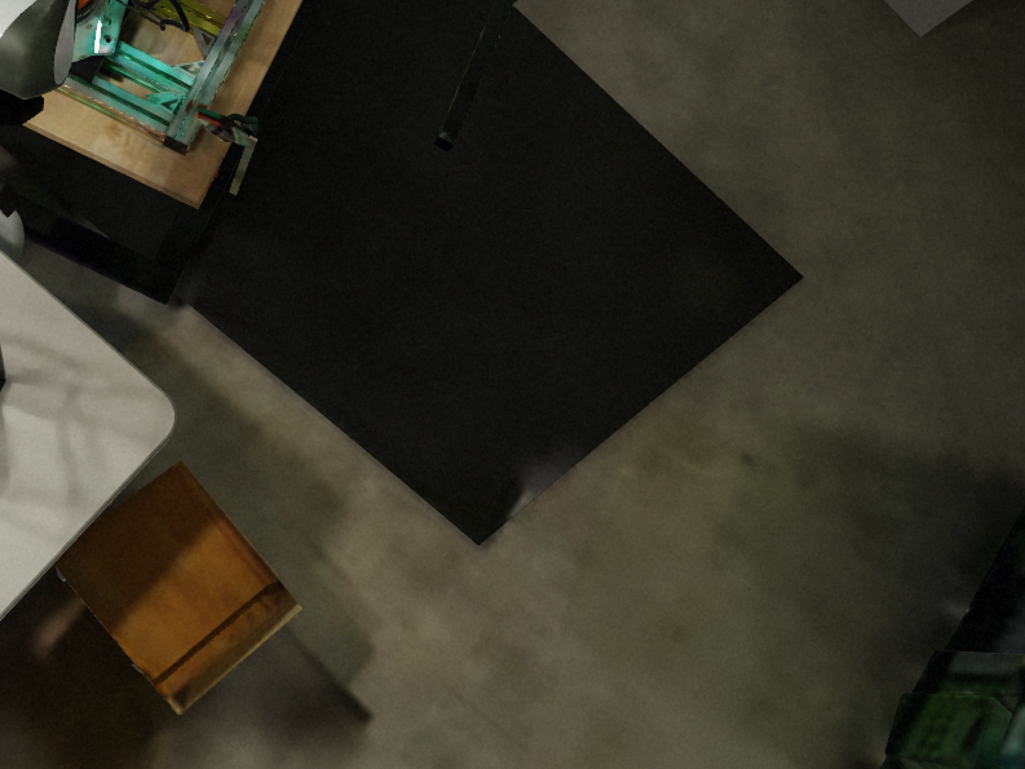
Prompt: Could you tell me the width of the wooden furniture at (200, 586)? No need to be exact. Write numbers in words.
Response: Twenty-seven centimetres

